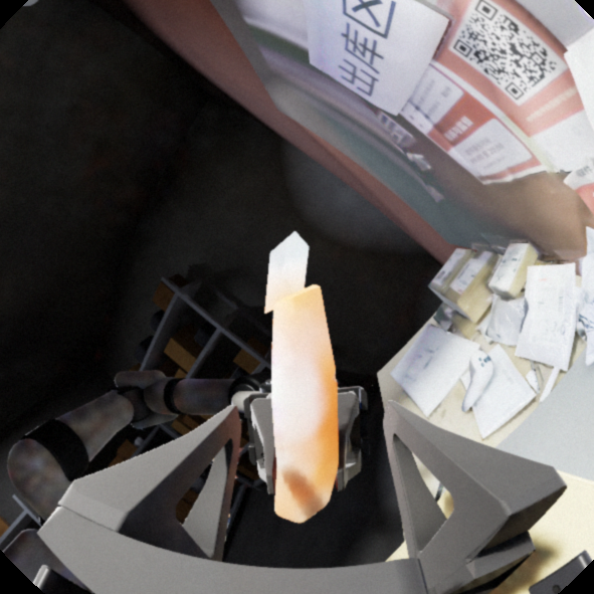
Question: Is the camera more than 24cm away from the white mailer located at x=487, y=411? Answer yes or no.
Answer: yes

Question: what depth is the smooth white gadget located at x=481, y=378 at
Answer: around 44.0cm

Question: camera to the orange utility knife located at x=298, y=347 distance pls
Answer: around 12.4cm

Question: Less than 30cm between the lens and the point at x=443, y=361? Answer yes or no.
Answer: no

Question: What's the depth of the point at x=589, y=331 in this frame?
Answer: around 23.6cm

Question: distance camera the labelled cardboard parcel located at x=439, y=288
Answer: around 66.7cm

